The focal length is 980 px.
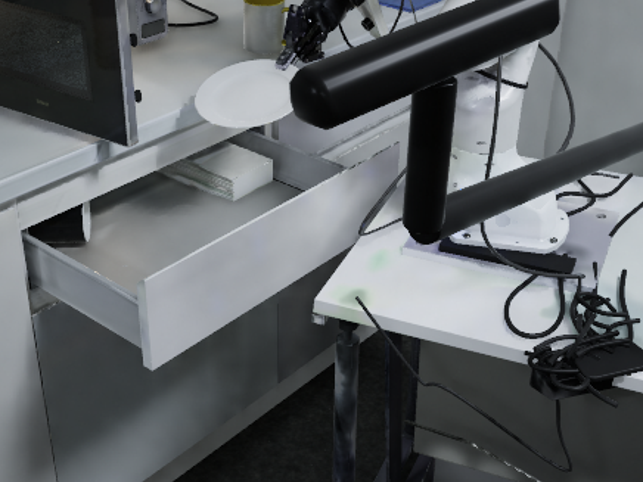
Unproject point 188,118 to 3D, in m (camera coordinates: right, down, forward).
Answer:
(-0.231, -0.212, 1.689)

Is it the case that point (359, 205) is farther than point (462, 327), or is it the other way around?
point (359, 205)

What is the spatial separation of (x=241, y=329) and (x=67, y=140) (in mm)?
643

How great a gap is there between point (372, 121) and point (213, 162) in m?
0.469

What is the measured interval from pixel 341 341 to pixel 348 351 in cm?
2.0

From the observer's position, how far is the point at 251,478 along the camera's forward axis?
2.166 metres

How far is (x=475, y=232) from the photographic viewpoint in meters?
1.552

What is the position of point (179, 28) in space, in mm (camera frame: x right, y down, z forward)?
(-296, -442, 2029)

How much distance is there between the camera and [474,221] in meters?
0.595

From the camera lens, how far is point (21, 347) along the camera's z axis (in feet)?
5.162

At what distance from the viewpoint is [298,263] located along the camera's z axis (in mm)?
1598

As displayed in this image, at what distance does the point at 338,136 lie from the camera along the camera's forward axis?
6.804 ft

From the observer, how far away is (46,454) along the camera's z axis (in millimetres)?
1706

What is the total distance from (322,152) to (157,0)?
1.533 ft

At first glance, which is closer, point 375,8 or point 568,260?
point 568,260

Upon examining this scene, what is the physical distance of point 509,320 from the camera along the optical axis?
54.74 inches

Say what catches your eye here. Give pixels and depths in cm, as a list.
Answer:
- white plate (260, 96): 162.1 cm

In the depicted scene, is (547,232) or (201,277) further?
(547,232)
